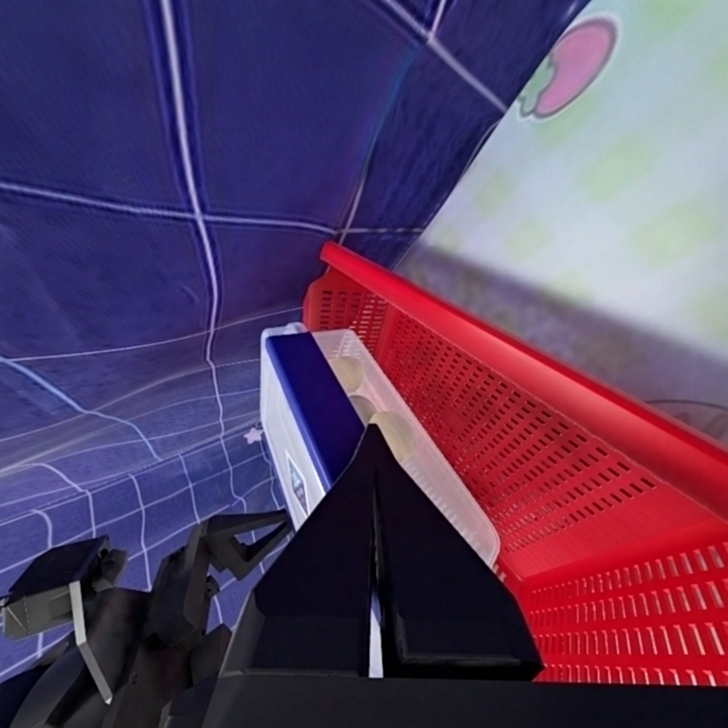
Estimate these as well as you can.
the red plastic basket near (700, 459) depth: 5.7 cm
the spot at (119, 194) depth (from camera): 10.2 cm
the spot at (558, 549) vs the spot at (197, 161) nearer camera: The spot at (197, 161)
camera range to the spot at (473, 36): 11.7 cm
